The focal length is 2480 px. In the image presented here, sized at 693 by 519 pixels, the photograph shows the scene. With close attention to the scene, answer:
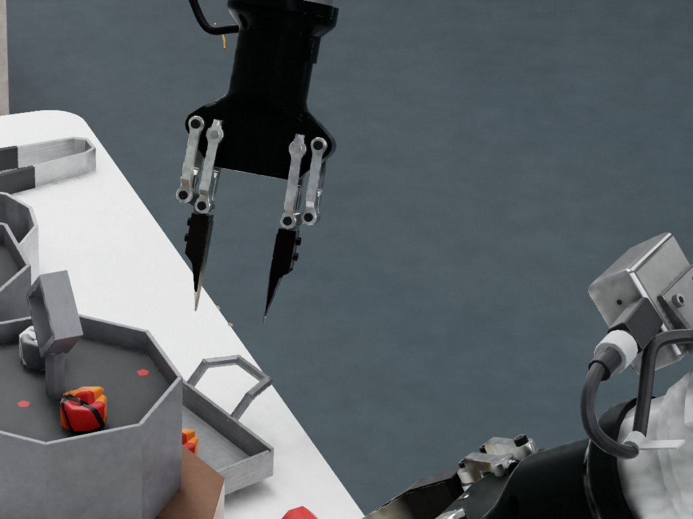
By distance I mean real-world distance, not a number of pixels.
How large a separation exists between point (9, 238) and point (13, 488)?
226 mm

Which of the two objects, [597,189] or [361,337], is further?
[597,189]

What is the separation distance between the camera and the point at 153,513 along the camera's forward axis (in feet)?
4.557

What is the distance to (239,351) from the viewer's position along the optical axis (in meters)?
1.695

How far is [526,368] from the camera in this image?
10.070 feet

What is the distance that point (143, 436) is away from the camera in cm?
134.8

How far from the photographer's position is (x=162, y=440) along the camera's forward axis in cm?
137.7

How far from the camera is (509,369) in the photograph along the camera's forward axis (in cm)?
306.5

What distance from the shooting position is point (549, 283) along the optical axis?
3259 mm

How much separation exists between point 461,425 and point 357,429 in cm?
12.5

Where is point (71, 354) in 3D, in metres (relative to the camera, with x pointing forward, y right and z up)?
(1.428, -0.158, -0.055)

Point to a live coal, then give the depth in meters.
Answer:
[78,414], 1.345 meters

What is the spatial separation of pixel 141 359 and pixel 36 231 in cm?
34.7

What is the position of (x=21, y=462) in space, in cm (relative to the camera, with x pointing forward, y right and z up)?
(133.3, -17.5, -10.9)

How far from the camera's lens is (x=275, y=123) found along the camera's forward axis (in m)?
1.532

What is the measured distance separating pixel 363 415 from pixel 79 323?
1.627m

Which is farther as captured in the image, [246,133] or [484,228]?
[484,228]

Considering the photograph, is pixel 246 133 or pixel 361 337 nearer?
pixel 246 133
